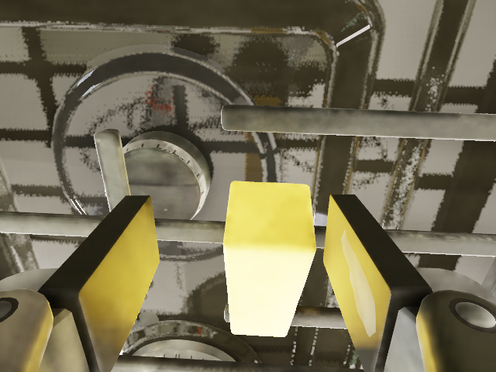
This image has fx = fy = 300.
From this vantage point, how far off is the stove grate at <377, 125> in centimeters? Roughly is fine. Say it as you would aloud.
ten centimetres

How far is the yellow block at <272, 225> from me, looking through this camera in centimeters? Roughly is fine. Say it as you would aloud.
nine centimetres

